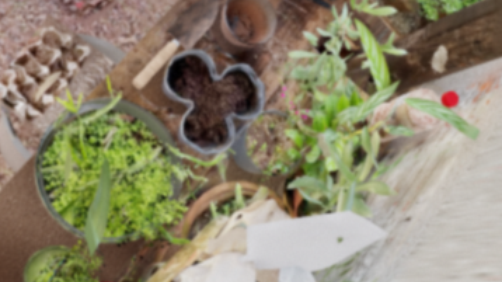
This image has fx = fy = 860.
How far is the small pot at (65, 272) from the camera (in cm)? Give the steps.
Actual size ~ 10.9 cm
Opposite edges: (24, 274), (88, 274)
Size in the image = 88 - 24 = 64 px
Depth = focal length * actual size / size in the image = 860 * 10.9 / 64 = 146.5 cm
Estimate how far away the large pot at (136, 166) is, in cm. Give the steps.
Actual size ~ 28.8 cm
Opposite edges: (47, 128), (183, 216)
Size in the image = sqrt((183 - 47)**2 + (216 - 128)**2) = 162 px
Depth = focal length * actual size / size in the image = 860 * 28.8 / 162 = 152.9 cm
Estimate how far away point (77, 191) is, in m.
1.537
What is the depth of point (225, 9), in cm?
171.2
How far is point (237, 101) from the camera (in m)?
1.735
